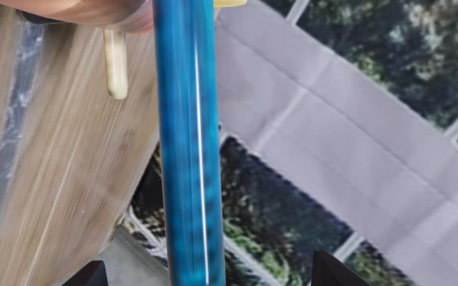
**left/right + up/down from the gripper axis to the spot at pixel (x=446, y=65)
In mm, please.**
right: 222 mm and down: 53 mm

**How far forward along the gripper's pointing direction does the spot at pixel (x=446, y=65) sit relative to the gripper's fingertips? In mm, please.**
325 mm

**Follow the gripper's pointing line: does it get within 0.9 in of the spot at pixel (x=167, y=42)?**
no

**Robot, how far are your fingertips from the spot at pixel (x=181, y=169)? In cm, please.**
2.6 cm

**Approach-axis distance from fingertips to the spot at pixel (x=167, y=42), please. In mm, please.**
22 mm

